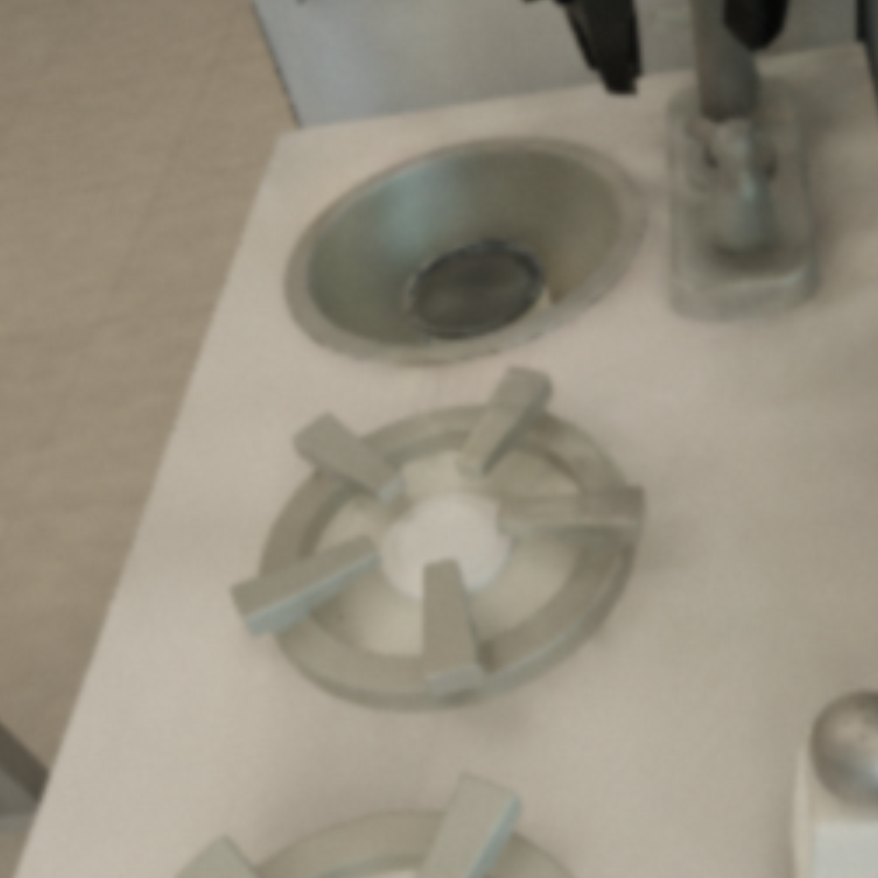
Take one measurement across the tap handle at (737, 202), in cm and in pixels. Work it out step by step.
Real span ~ 4.9 cm
Opposite edges: (721, 122), (748, 254)
Apparent span = sqrt((748 - 721)**2 + (254 - 122)**2) = 135 px
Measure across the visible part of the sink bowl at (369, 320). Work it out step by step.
Real span ~ 16.0 cm
Opposite edges: (290, 309), (639, 193)
Apparent span = sqrt((639 - 290)**2 + (309 - 193)**2) = 368 px
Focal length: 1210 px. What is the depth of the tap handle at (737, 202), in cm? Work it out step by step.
Depth = focal length * real span / apparent span = 1210 * 4.9 / 135 = 43.9 cm
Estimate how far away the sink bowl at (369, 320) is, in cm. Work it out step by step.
Depth = focal length * real span / apparent span = 1210 * 16.0 / 368 = 52.6 cm
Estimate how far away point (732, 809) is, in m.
0.336
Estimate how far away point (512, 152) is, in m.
0.572
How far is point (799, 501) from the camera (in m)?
0.403
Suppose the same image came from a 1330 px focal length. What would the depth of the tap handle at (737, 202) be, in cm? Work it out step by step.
Depth = focal length * real span / apparent span = 1330 * 4.9 / 135 = 48.3 cm
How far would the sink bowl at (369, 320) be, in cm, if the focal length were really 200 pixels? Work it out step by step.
Depth = focal length * real span / apparent span = 200 * 16.0 / 368 = 8.7 cm
